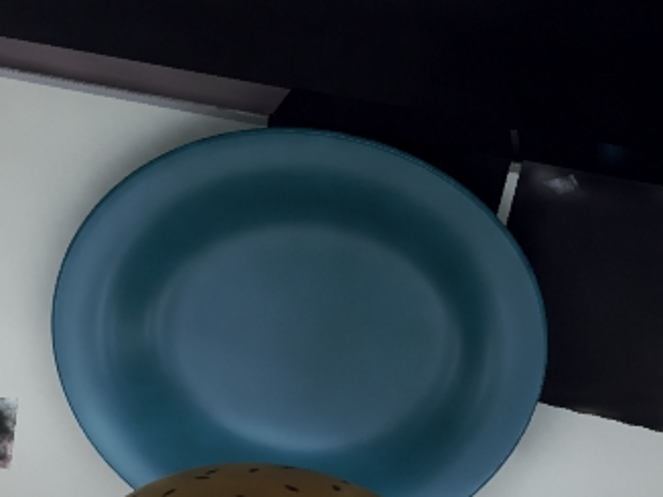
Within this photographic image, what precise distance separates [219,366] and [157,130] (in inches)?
2.08

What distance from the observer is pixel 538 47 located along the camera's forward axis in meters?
0.929

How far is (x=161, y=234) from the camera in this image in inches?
7.68

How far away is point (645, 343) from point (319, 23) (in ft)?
2.588

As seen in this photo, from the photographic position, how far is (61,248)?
211mm

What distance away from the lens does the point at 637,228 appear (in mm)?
191

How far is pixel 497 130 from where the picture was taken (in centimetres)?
20.7

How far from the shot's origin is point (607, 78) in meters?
0.932

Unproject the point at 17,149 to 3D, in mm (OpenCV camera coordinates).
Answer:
(-67, -21, 203)

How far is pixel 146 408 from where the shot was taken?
21.2cm

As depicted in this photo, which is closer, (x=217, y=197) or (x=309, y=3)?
(x=217, y=197)

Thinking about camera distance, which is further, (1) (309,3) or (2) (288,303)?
(1) (309,3)

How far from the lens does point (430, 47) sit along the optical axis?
3.093ft

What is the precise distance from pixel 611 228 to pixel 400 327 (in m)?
0.046

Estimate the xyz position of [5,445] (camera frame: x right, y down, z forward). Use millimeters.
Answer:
(-80, 48, 233)

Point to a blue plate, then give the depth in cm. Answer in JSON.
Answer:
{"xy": [325, 303], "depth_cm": 20.2}

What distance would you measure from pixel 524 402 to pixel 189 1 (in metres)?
0.826
